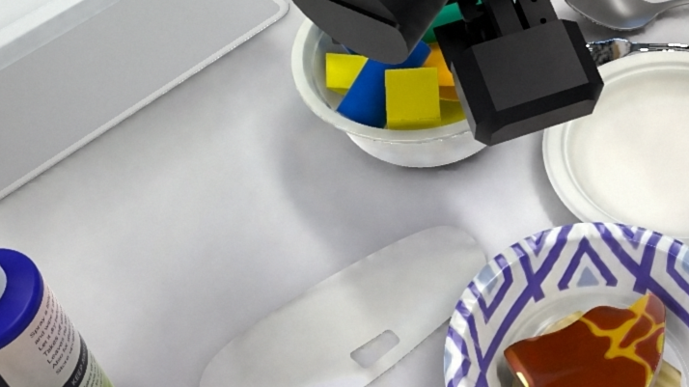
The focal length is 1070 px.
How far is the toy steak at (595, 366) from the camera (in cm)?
51.0
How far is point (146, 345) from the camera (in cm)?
57.3
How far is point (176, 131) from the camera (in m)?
0.69
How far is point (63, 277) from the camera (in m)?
0.61
